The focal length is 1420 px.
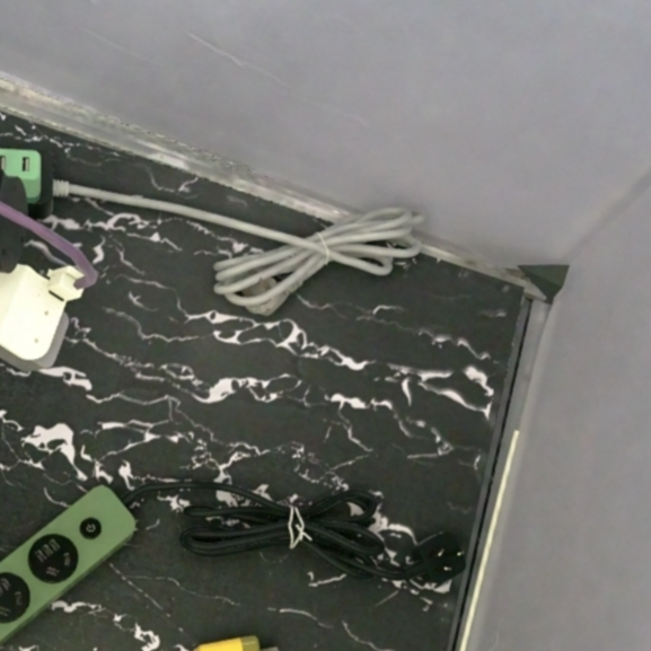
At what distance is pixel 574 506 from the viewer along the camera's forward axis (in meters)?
1.007

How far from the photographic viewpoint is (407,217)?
119.6 cm

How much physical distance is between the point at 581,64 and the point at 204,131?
36.8cm

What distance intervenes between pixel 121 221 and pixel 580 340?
0.387m

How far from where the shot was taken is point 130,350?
114.1cm

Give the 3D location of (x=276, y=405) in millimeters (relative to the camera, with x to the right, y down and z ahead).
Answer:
(-39, 65, 1154)

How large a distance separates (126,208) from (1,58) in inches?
6.88

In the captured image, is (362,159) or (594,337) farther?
(362,159)

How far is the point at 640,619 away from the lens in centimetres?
83.3

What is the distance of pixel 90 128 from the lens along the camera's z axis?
1198mm

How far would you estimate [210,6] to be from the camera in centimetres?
104.6

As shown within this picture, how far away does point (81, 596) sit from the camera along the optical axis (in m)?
1.074

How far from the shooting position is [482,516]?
119.8cm

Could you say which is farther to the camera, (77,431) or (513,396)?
(513,396)

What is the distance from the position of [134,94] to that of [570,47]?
40.0cm

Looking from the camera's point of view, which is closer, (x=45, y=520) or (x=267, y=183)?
(x=45, y=520)

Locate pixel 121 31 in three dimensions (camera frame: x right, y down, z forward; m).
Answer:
(-0.160, -0.231, 1.112)
